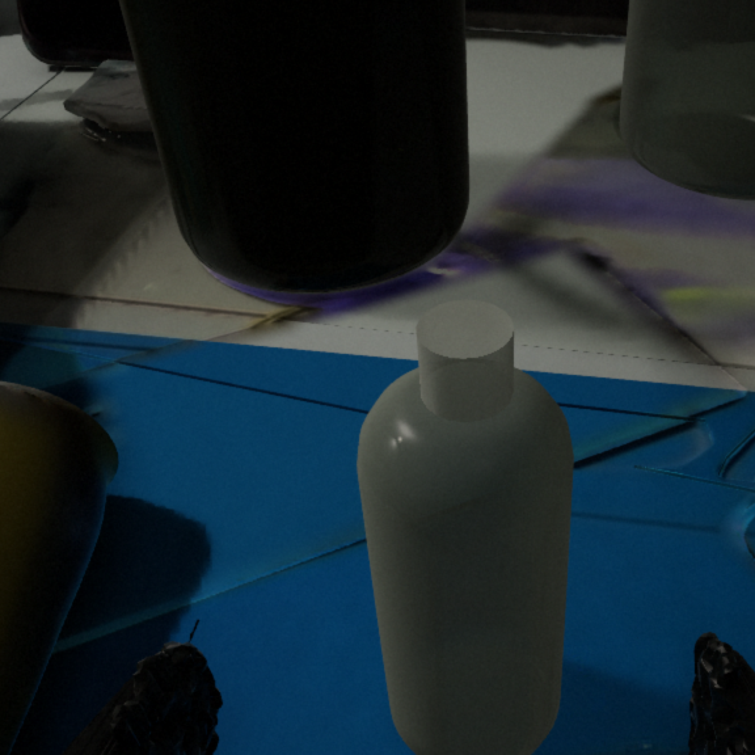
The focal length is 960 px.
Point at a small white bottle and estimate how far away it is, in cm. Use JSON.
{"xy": [479, 600], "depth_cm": 11.6}
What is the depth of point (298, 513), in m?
0.188
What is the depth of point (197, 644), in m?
0.165
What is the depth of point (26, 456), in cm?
16.1
